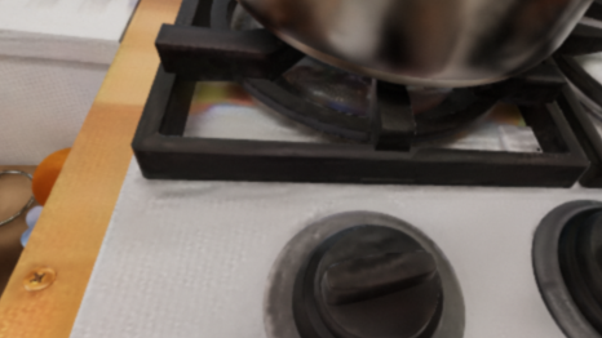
Q: Range to point 302,205? Measure in cm. Format: JSON
A: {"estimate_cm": 9.5}
Q: Need the closer of point 426,132 and point 566,316 to the camera. Format: JSON
A: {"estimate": "point 566,316"}
Q: Estimate the true distance between point 566,316 and point 426,132. Measure in cm. Format: JSON
A: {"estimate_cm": 6.5}
Q: Estimate how far from the lens point 149,149 is. Measure in cm. Format: JSON
A: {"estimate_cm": 9.3}
Q: Is it the case that point 145,80 lies farther from the camera than point 51,314? Format: JSON
A: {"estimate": true}
Q: How far is point 503,112 from where the picture was taken? Measure in cm. Format: JSON
A: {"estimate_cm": 12.2}
